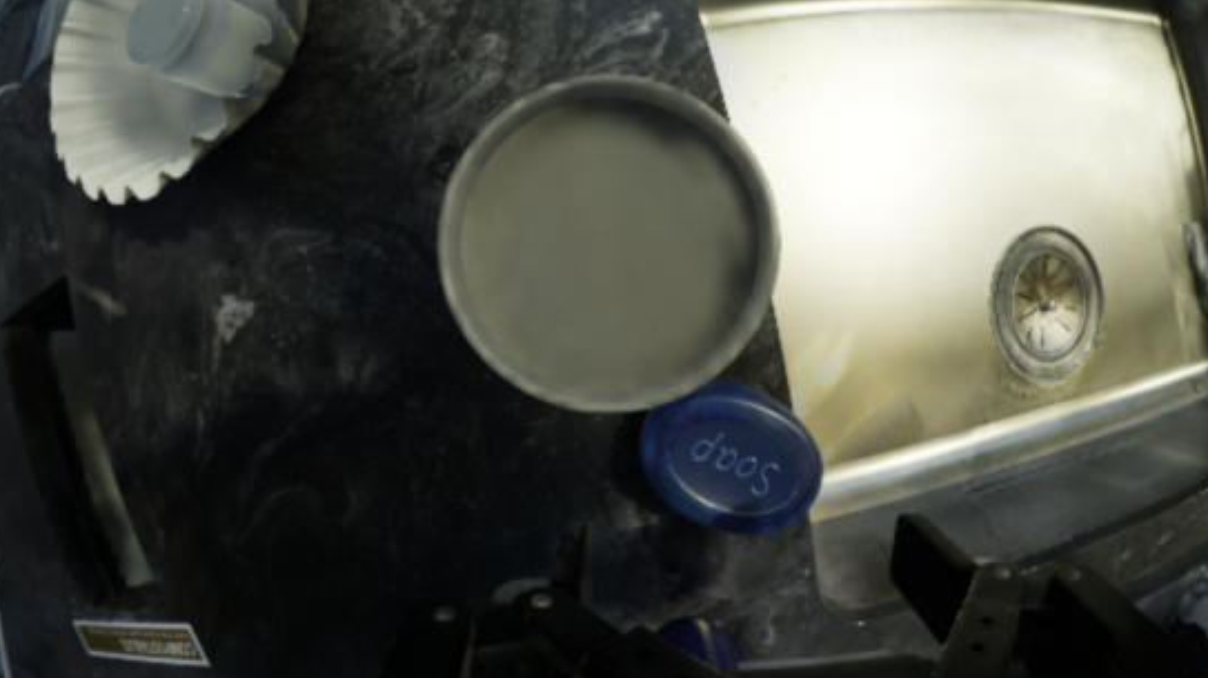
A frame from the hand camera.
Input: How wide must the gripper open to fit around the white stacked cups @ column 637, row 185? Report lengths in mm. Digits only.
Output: 58
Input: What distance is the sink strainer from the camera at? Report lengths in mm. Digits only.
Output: 379
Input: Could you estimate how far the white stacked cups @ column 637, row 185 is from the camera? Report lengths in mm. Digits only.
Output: 98
